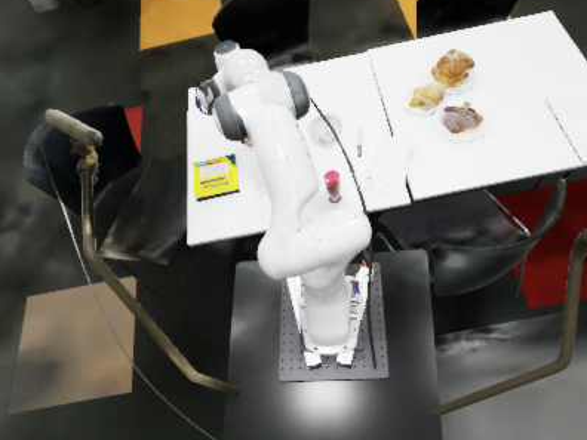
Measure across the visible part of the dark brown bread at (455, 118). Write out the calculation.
True size ≈ 11.9 cm
Edge pixels: (442, 123), (476, 113)
Size in the image = √((476 - 442)² + (123 - 113)²) = 35 px
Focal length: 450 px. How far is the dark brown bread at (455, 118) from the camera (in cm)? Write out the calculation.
Distance from the camera = focal length · true size / size in the image = 450 · 11.9 / 35 = 153.0 cm
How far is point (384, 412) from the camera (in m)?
1.19
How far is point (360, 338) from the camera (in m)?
1.23
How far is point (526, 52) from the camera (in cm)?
171.8
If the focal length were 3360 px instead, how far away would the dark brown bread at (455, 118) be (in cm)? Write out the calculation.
Distance from the camera = focal length · true size / size in the image = 3360 · 11.9 / 35 = 1142.4 cm
